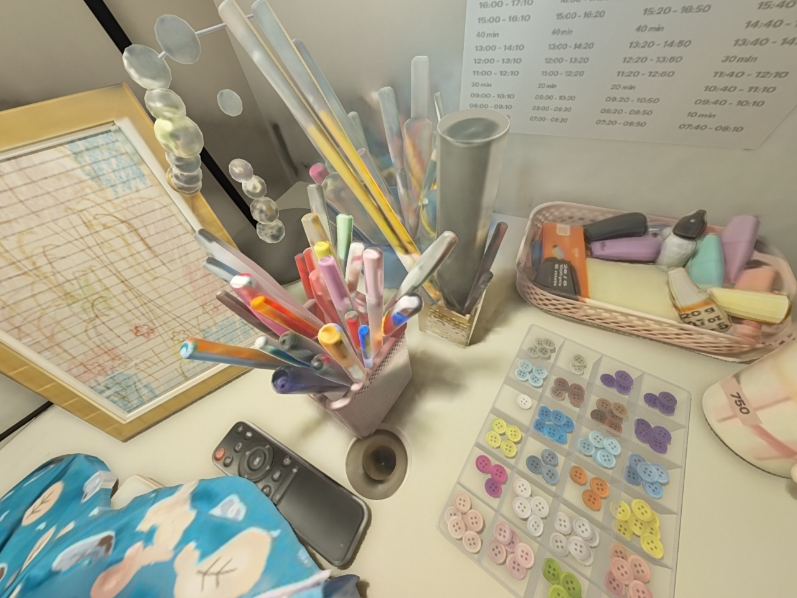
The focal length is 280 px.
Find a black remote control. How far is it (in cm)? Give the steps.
Location: (265, 458)
Endpoints: (228, 431), (357, 541)
Size in pixels = sqrt((357 - 228)^2 + (541 - 431)^2) = 170 px
Real size: about 13.9 cm
Depth = focal length * real size / size in pixels = 280 * 13.9 / 170 = 22.9 cm
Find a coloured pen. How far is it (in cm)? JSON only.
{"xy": [226, 271], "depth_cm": 16.9}
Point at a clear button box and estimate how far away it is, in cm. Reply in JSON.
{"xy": [616, 442], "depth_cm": 20.5}
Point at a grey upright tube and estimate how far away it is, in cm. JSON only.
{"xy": [481, 151], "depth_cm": 14.1}
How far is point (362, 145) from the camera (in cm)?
23.2
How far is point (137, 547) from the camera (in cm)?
17.9
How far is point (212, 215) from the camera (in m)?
0.22
